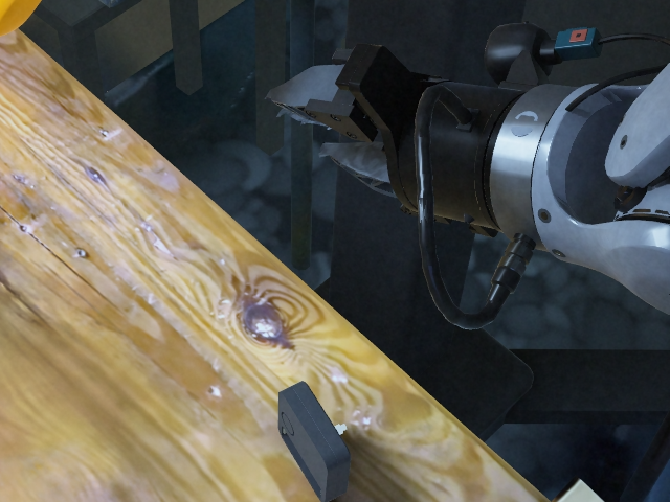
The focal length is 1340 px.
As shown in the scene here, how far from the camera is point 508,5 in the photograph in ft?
3.52

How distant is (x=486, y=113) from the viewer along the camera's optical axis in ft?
2.02

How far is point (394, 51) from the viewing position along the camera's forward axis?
3.642 feet

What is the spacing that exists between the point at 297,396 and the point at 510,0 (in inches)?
17.43

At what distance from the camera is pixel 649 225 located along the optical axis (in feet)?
1.75

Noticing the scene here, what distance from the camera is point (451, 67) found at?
1.07 m

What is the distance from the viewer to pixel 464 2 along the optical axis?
101.3cm

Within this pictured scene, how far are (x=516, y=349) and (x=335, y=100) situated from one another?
1.06 metres

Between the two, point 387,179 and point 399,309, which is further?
point 399,309

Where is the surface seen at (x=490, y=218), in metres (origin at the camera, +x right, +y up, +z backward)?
(0.072, 0.015, -0.619)

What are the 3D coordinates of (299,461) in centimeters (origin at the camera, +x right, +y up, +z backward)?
(-2.1, -12.7, -80.6)

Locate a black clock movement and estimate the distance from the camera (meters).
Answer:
[303,438], 0.771 meters

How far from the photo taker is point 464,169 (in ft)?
2.02

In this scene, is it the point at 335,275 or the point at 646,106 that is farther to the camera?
the point at 335,275

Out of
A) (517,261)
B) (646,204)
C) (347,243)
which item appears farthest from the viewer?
(347,243)

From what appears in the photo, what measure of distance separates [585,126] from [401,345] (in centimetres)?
87.4

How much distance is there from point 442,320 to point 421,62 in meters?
0.45

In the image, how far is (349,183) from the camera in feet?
4.28
